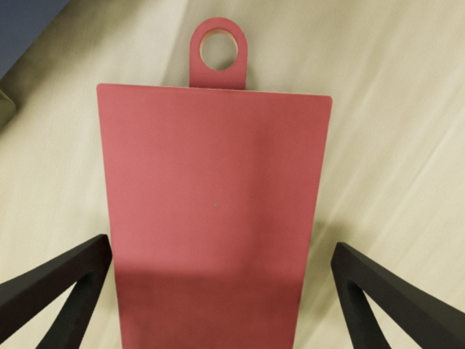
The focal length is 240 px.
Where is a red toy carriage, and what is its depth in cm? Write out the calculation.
Position in the image: (184, 277)
Opposite edges: (111, 241), (313, 221)
Apparent span = sqrt((313 - 111)^2 + (241 - 221)^2) = 203 px
Real span: about 7.2 cm
Depth = focal length * real span / apparent span = 240 * 7.2 / 203 = 8.5 cm
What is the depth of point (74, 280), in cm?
8.3
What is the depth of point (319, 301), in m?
0.151
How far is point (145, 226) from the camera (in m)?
0.085
